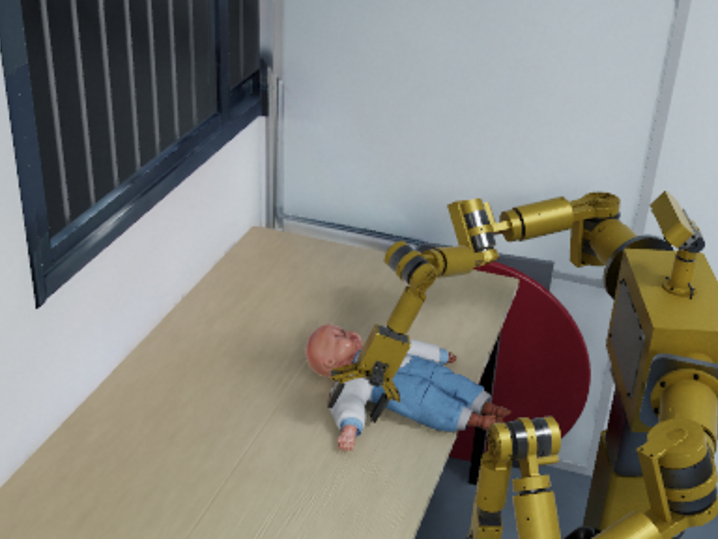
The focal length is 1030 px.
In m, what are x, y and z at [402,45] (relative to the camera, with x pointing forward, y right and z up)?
(2.845, 0.121, 0.615)

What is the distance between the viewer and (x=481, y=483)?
1672 millimetres

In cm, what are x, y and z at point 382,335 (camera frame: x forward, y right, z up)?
(218.6, 4.9, -14.0)

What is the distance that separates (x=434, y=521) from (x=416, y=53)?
138.5cm

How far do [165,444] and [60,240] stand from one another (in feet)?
1.605

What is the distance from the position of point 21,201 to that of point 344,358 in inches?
31.91

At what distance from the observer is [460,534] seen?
3.077 meters

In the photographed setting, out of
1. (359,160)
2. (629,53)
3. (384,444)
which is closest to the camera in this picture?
(384,444)

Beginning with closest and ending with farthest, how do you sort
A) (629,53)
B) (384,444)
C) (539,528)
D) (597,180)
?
(539,528) → (384,444) → (629,53) → (597,180)

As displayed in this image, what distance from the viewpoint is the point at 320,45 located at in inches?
115.17

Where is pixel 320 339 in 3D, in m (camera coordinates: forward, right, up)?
(2.440, -0.090, -0.165)

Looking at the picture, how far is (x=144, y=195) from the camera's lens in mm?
2488

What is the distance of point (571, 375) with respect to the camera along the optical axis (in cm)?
306.8

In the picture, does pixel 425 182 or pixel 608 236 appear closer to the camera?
pixel 608 236

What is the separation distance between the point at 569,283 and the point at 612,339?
0.806 meters

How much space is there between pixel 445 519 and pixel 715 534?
82.3 cm

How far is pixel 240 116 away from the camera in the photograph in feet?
9.639

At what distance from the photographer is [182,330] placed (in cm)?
263.7

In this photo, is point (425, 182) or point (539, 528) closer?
point (539, 528)

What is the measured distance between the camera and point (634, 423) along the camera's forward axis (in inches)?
80.21

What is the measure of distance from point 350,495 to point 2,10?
1.143 metres

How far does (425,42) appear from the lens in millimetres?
2819

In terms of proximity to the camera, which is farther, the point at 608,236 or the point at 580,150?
the point at 580,150
